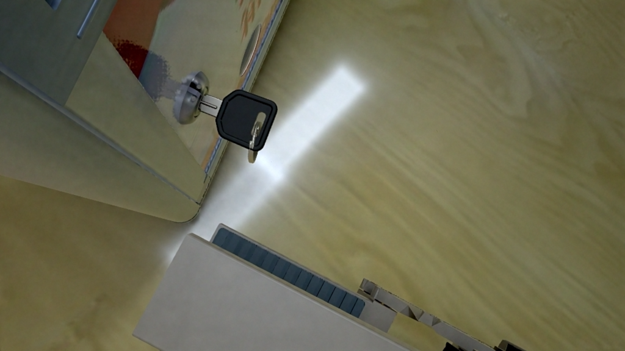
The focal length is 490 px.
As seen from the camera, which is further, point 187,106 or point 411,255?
point 411,255

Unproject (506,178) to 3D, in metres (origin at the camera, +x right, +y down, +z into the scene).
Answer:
(0.143, 0.002, 0.361)

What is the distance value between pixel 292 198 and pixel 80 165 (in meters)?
0.23

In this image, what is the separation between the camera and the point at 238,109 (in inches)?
7.40

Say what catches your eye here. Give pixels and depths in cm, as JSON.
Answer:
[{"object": "black headed key", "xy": [242, 111], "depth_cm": 18.8}]

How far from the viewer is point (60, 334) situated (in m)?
0.31

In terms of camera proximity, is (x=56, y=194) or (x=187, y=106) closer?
(x=187, y=106)

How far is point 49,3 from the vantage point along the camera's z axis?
0.245 feet

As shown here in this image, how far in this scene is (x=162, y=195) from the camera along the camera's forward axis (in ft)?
0.64

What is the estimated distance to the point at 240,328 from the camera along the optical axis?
0.09 metres

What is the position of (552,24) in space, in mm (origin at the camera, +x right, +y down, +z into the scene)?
(188, -119, 382)

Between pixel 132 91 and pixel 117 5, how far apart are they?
27mm

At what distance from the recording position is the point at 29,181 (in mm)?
104

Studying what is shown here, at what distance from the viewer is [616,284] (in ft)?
1.19

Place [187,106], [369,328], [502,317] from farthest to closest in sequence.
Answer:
[502,317] > [187,106] > [369,328]

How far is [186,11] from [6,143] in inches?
3.06

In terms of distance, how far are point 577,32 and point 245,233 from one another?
301 millimetres

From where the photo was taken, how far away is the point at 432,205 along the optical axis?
0.35 m
